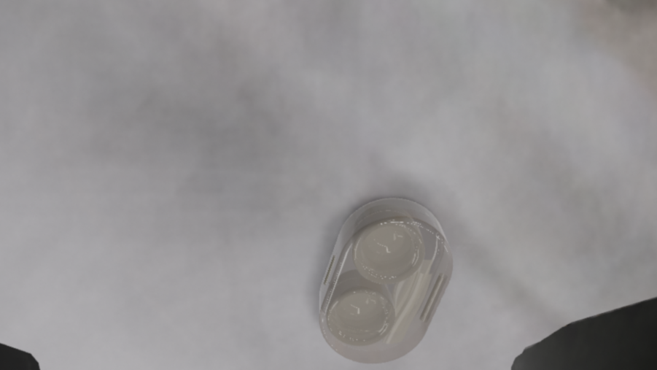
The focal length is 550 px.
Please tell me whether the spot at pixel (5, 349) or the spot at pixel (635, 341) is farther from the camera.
The spot at pixel (5, 349).
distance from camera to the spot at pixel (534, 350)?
~75mm.
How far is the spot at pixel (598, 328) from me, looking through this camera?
~56mm.
